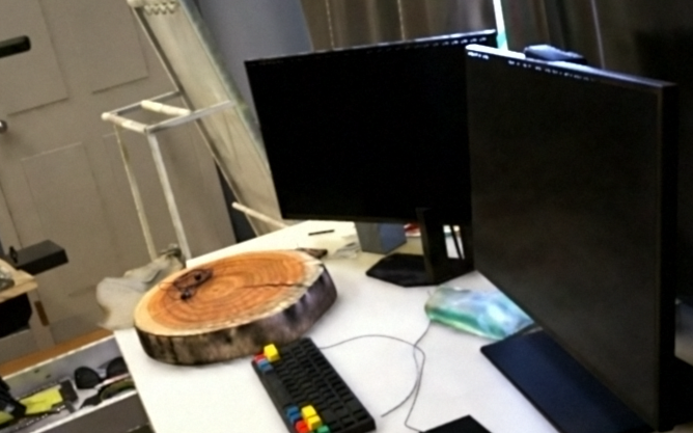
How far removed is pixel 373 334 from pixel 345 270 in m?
0.316

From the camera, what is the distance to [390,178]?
158.4 centimetres

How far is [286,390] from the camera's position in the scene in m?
1.306

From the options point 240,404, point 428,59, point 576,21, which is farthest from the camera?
point 428,59

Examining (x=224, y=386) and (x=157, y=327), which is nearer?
(x=224, y=386)

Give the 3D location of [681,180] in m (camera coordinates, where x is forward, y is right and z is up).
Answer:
(1.116, 0.414, 0.045)

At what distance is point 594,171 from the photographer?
0.956 metres

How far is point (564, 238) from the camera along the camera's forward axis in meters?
1.056

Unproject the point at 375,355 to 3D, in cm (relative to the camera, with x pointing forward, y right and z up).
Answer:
(138.3, 4.4, -21.3)

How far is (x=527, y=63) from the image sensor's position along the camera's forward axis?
1.103 meters

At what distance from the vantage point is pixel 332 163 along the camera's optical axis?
1.653m

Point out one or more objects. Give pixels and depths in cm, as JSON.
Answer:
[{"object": "black keyboard", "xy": [309, 387], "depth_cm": 129.1}, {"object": "earphones", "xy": [198, 275], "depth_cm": 166.5}, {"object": "black monitor", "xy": [561, 188], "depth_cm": 104.6}]

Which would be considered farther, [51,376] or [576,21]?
[51,376]

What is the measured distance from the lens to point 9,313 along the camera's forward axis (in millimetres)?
2170

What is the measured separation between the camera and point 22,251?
2378mm

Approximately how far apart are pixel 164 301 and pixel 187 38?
1.028 m

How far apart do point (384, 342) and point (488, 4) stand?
0.558 meters

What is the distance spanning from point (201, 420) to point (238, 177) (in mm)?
1536
